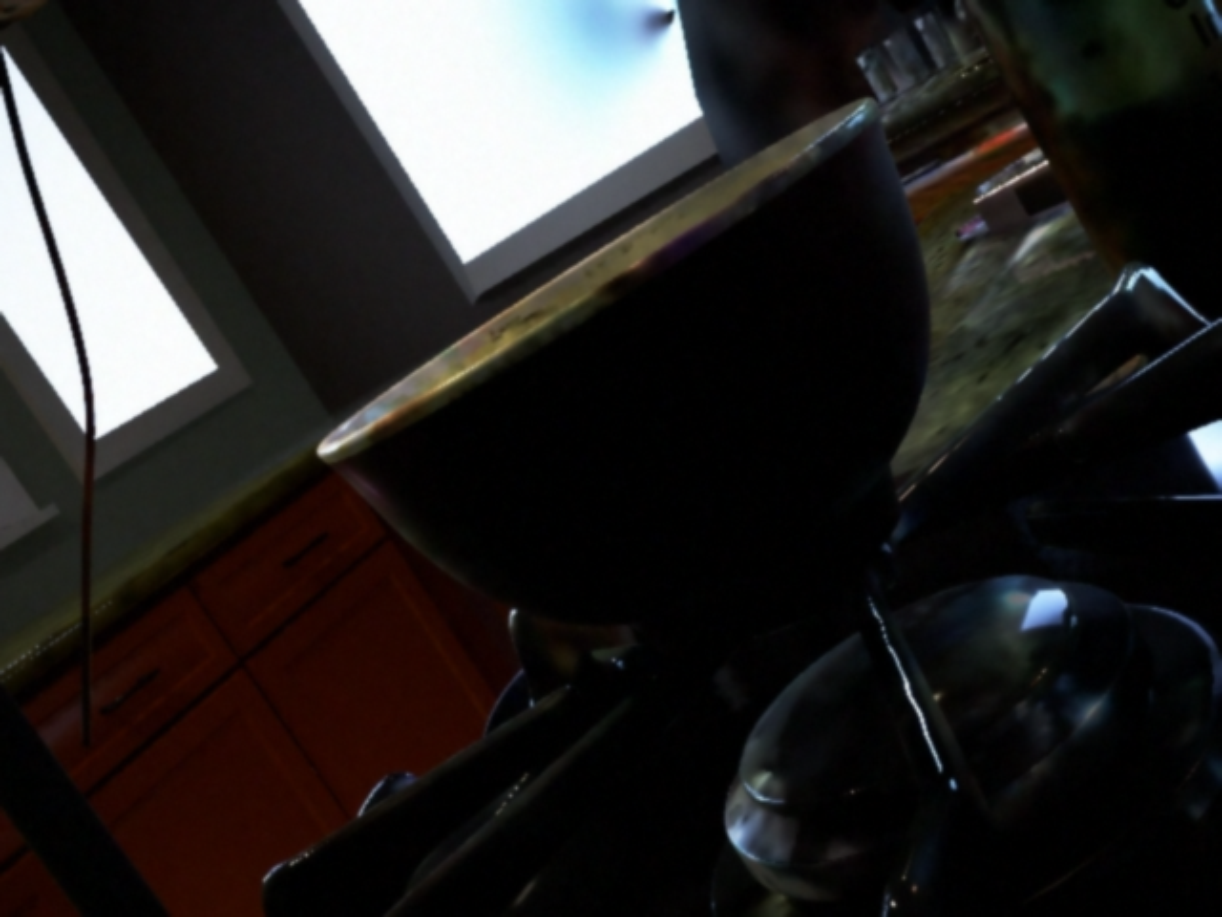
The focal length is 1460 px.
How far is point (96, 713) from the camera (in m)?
2.116
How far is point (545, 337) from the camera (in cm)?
20.3
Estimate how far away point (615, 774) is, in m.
0.246
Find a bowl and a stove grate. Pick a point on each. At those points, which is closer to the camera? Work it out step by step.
Bowl: pixel (543, 453), depth ≈ 21.2 cm
Stove grate: pixel (1049, 451), depth ≈ 34.1 cm
Depths: 21.2 < 34.1
Closer to the camera: bowl
